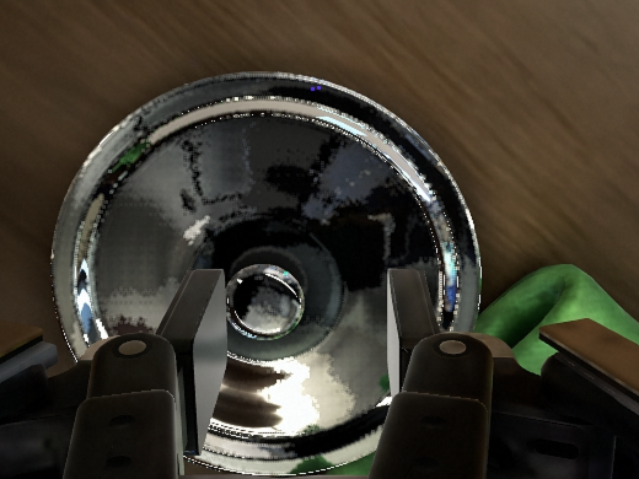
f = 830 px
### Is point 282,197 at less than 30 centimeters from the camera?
Yes.

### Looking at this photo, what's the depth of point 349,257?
18.8 centimeters.

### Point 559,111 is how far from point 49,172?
11.5 centimeters.

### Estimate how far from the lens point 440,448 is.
9.1 centimeters.

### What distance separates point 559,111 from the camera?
18.6 centimeters.

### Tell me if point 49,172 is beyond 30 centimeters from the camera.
No.

